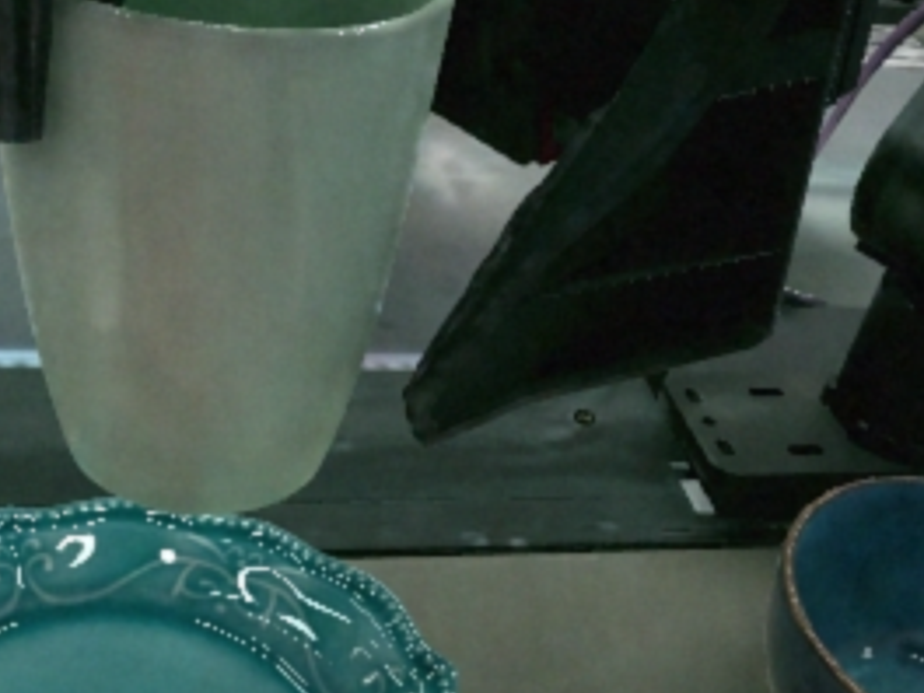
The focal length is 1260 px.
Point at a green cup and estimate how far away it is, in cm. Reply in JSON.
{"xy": [173, 246], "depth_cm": 20.5}
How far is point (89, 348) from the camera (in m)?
0.23
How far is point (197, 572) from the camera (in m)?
0.39
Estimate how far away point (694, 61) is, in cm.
21.0
